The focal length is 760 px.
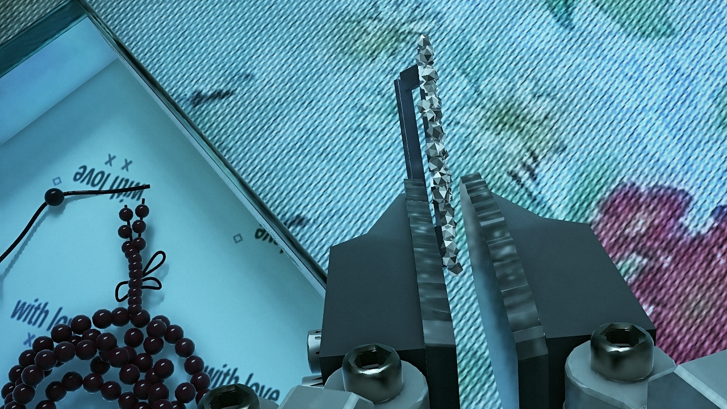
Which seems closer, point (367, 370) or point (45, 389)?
point (367, 370)

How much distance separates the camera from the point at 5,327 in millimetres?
224

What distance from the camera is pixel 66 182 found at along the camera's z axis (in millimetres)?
236

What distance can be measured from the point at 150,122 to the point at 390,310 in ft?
0.57

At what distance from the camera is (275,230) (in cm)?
19.9

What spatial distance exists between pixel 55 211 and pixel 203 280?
5.2 cm

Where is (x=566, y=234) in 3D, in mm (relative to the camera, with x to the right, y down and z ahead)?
(26, 4, 98)

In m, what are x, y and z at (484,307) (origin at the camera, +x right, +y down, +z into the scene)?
(0.017, 0.014, 0.107)

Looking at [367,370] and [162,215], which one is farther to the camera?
[162,215]

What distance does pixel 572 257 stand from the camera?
0.09 m

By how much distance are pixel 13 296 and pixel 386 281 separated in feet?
0.57

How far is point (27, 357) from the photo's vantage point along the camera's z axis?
0.21 metres

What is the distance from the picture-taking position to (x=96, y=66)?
24.5 centimetres

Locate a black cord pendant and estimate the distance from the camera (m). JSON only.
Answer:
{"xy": [58, 196], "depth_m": 0.231}

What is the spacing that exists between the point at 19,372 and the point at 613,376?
18.6cm

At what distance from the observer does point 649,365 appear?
0.222ft

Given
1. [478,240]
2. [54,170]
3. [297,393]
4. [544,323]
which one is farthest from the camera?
[54,170]

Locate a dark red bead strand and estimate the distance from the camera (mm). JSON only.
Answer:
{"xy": [156, 393], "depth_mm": 206}

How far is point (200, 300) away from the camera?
8.75 inches

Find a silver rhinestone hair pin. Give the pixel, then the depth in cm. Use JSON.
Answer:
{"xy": [437, 134], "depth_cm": 12.3}
